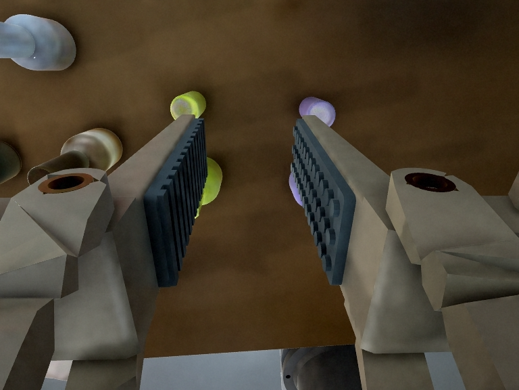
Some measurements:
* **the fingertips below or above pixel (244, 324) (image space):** above
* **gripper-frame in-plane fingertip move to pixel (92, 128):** left 112 millimetres / down 27 millimetres
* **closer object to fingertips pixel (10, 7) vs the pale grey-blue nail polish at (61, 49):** the pale grey-blue nail polish at (61, 49)
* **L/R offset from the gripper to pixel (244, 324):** left 7 millimetres
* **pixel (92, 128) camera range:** 223 millimetres
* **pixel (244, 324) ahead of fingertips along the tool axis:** 113 millimetres
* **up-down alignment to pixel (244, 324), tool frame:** down 213 millimetres
